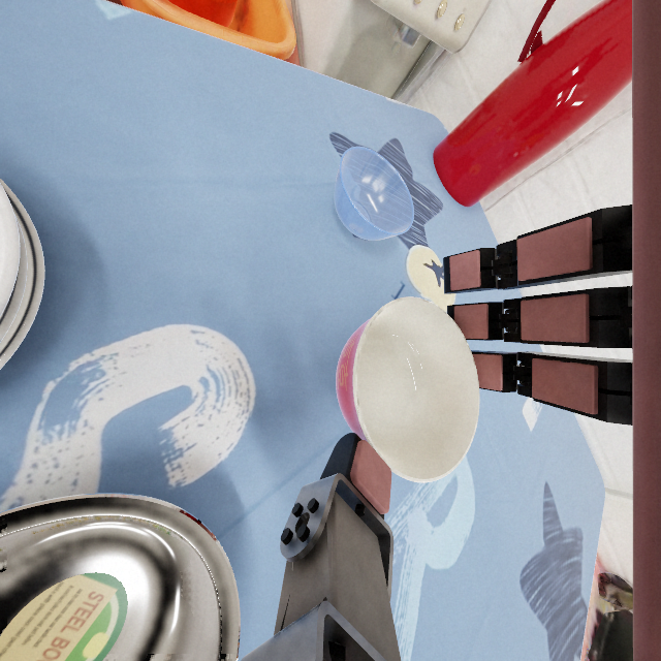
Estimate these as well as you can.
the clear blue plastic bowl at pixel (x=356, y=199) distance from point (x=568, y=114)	291 mm
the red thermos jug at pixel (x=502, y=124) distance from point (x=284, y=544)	499 mm
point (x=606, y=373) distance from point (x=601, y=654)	786 mm
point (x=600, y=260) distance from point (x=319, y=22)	544 mm
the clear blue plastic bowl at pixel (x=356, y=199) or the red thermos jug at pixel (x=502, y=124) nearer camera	the clear blue plastic bowl
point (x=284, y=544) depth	74 mm
